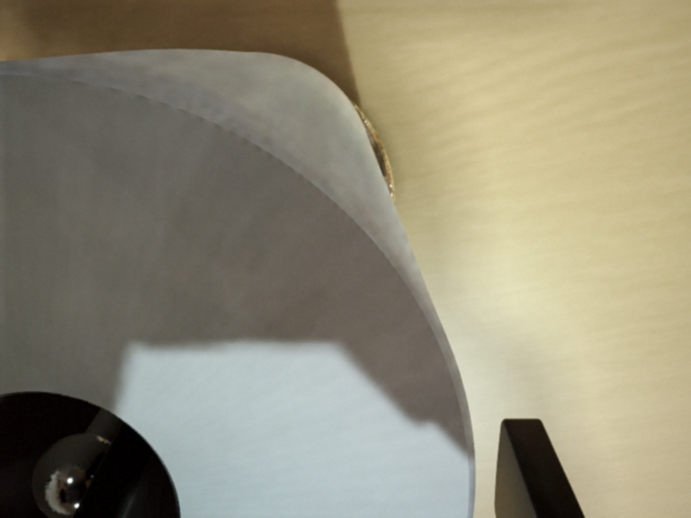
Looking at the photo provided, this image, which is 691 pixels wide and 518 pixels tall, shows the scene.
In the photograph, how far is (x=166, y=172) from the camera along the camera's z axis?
9.5cm

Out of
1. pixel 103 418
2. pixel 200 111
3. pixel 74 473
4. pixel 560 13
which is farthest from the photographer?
pixel 560 13

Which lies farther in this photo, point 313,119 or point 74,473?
point 313,119

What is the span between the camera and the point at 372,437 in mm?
108

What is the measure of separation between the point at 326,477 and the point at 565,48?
315 millimetres

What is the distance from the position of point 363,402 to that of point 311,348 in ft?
0.04

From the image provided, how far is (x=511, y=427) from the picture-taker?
0.12 meters

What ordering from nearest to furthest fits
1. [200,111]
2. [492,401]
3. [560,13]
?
[200,111], [560,13], [492,401]

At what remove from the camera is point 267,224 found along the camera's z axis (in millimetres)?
98

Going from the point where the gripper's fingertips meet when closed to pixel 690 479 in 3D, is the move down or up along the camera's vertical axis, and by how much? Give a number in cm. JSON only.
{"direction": "down", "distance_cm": 10.8}

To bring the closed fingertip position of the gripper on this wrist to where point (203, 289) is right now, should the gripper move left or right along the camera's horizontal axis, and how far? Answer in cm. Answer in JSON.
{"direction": "left", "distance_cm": 1.8}

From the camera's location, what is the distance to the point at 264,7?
355 millimetres

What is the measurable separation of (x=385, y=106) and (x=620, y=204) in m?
0.14

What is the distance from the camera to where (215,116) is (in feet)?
0.31

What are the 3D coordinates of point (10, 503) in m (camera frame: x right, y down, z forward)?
(-0.064, 0.047, 0.132)

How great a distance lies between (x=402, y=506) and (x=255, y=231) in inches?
2.01

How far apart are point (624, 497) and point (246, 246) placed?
1.438 ft

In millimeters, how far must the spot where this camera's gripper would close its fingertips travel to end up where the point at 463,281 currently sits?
282

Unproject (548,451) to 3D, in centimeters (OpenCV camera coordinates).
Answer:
(3.4, 3.2, 11.4)

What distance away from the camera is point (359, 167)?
0.14 m

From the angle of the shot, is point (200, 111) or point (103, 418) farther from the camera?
point (103, 418)

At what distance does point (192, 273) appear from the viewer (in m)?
0.10

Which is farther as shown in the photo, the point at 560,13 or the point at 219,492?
the point at 560,13

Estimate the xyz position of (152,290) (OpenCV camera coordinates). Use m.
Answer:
(-0.028, 0.005, 0.100)

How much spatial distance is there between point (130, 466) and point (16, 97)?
58mm

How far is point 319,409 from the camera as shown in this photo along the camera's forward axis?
0.349ft

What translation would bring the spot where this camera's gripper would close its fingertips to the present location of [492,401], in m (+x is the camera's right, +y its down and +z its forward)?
(0.095, 0.053, 0.298)
